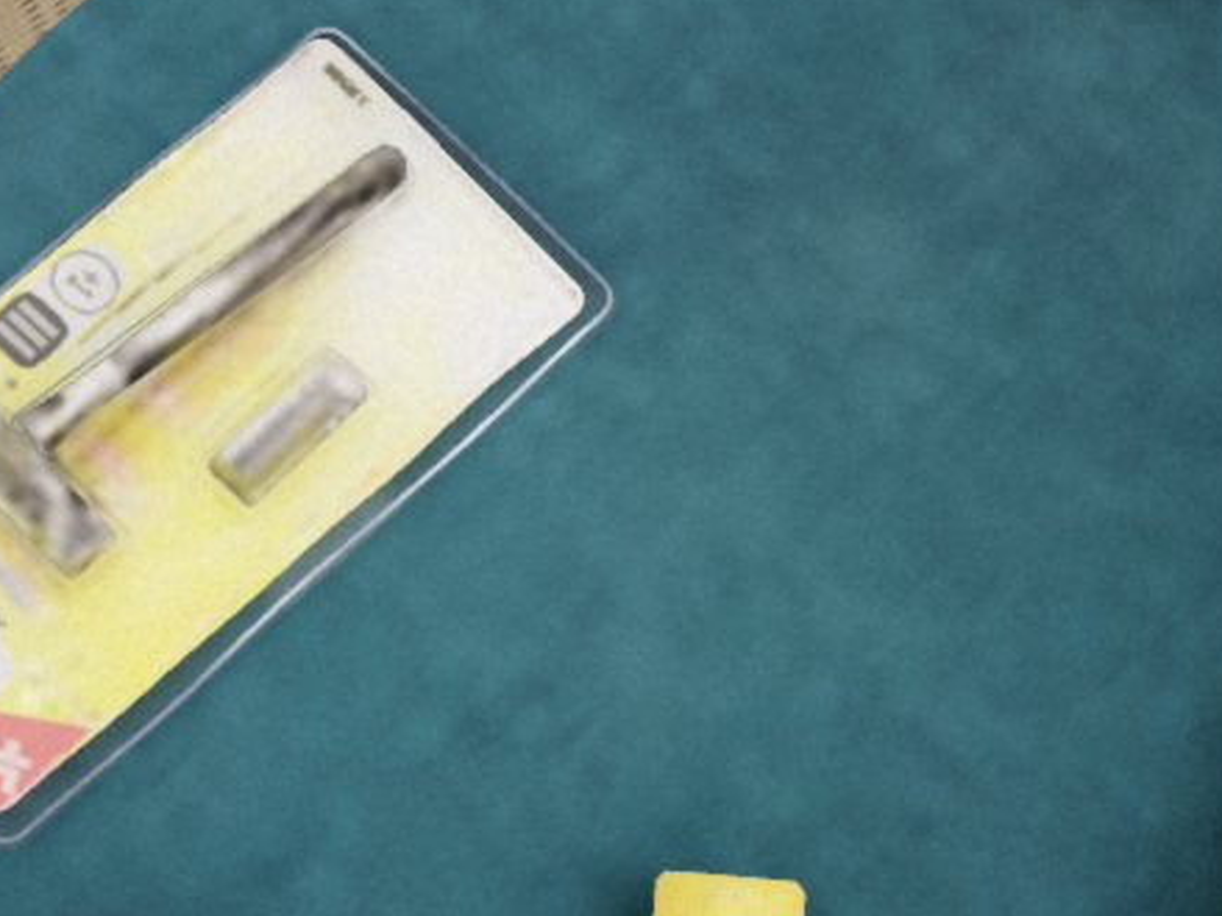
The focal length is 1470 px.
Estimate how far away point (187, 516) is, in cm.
34.1
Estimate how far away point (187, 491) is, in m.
0.34
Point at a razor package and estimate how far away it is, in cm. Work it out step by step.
Pixel: (6, 455)
Endpoints: (19, 268), (307, 592)
Span in pixels = sqrt((307 - 19)**2 + (592 - 268)**2) = 433 px
Physical span ~ 10.3 cm
Depth = focal length * physical span / span in pixels = 1470 * 10.3 / 433 = 35.0 cm
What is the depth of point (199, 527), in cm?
34.1
